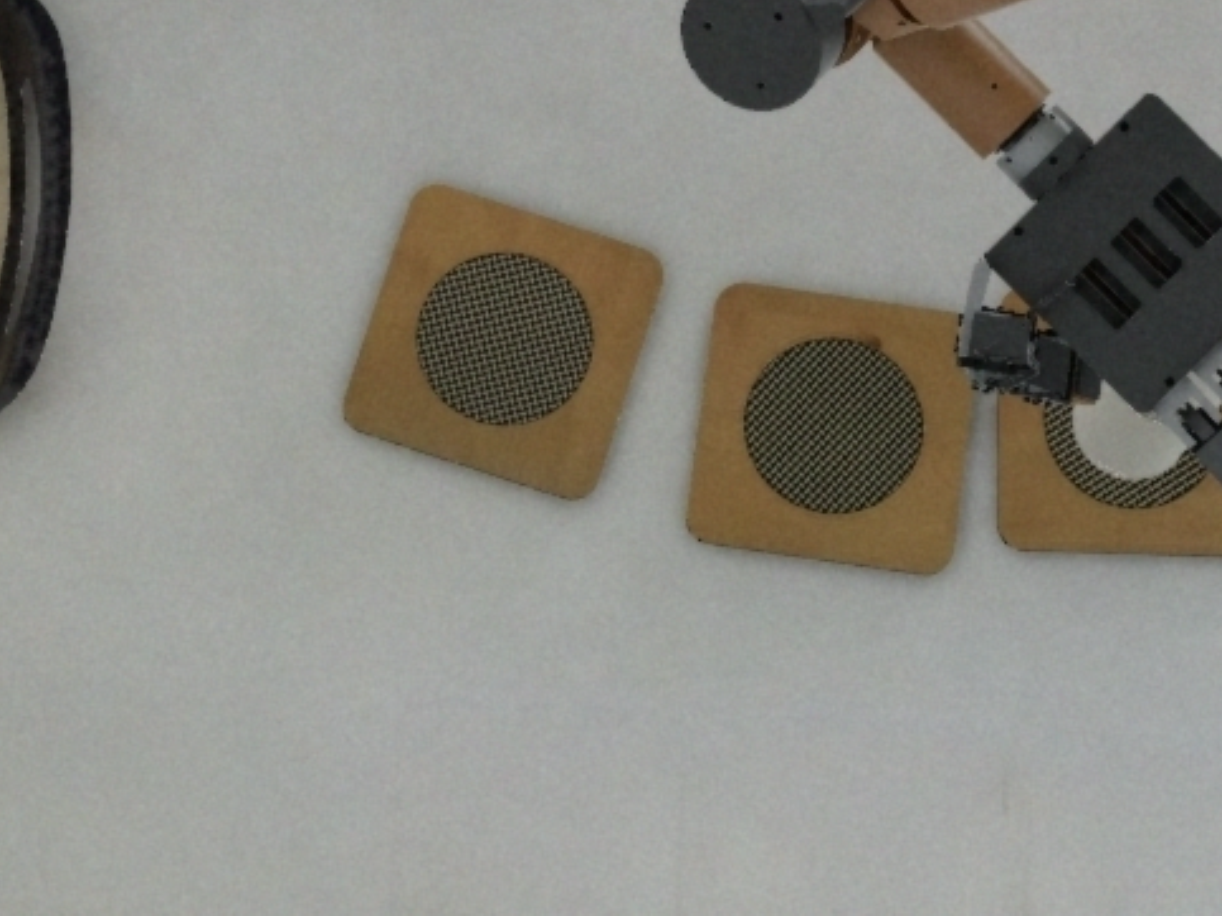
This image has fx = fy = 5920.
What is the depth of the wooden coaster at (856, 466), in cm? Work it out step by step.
True span ≈ 14.9 cm
Edge pixels: (701, 409), (965, 447)
Apparent span = sqrt((965 - 701)^2 + (447 - 409)^2) = 267 px
Depth = focal length * true span / apparent span = 5920 * 14.9 / 267 = 330.4 cm
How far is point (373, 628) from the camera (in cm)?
329.2
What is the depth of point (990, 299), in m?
3.337
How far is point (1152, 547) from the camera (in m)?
3.287
